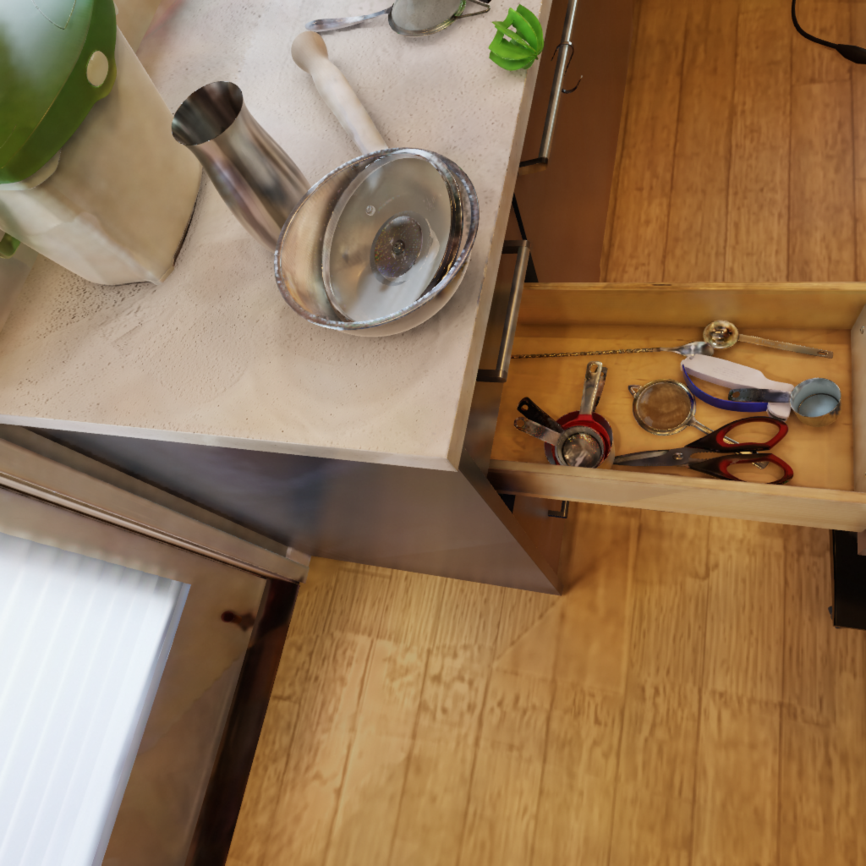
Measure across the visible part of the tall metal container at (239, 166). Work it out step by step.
Real size ≈ 7.5 cm
Edges: (214, 186), (275, 140)
Apparent size = √((275 - 214)² + (186 - 140)²) = 76 px
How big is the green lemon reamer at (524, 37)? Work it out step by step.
Real size ≈ 5.2 cm
Edges: (493, 37), (542, 37)
Apparent size = 542 - 493 = 49 px
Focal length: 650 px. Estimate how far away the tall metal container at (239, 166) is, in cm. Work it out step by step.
Distance = focal length × real size / apparent size = 650 × 7.5 / 76 = 64.1 cm
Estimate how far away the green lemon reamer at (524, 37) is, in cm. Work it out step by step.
Distance = focal length × real size / apparent size = 650 × 5.2 / 49 = 69.0 cm
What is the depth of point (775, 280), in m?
1.504
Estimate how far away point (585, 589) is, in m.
1.369
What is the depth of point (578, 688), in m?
1.300
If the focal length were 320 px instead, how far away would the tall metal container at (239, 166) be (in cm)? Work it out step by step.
Distance = focal length × real size / apparent size = 320 × 7.5 / 76 = 31.6 cm
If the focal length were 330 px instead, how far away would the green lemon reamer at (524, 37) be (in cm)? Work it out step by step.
Distance = focal length × real size / apparent size = 330 × 5.2 / 49 = 35.0 cm
